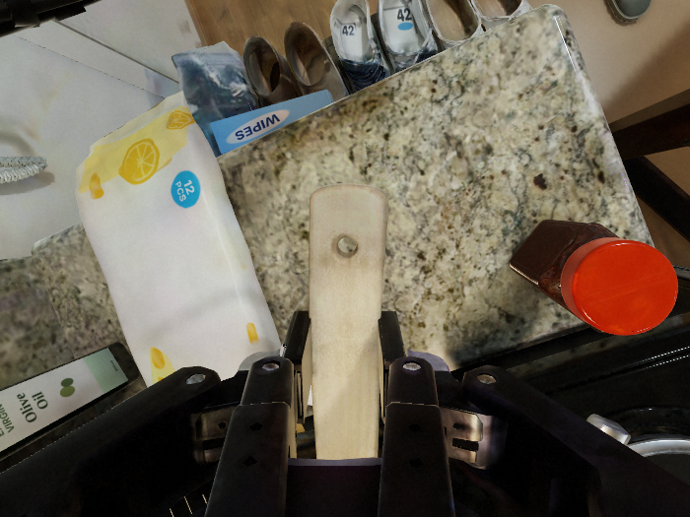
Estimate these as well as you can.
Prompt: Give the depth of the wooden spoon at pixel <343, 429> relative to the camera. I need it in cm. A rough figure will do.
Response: 16

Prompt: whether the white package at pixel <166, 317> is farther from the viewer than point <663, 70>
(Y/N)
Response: N

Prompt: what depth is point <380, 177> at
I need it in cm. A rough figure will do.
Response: 40

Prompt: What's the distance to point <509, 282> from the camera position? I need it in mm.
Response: 384

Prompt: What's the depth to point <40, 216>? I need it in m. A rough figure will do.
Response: 0.53

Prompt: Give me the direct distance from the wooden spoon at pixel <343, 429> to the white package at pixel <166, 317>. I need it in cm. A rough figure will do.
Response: 28

